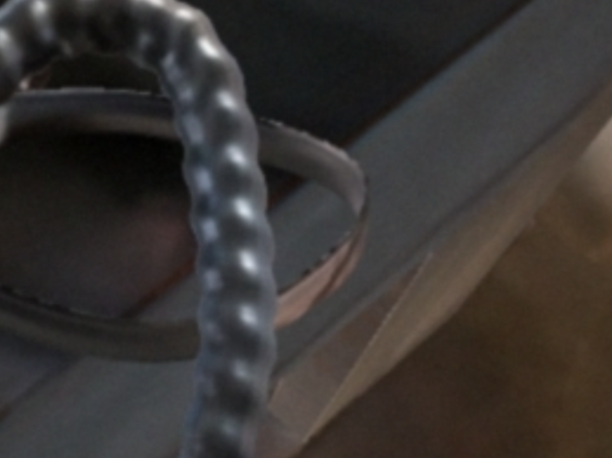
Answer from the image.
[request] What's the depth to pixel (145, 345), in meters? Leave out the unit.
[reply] 0.338
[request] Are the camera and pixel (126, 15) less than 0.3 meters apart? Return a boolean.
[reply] True
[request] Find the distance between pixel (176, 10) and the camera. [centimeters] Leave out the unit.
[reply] 16.0
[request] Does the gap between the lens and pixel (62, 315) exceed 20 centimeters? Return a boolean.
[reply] True
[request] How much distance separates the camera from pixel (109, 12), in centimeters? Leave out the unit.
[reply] 15.8
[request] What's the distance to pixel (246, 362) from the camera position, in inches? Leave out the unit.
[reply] 5.9
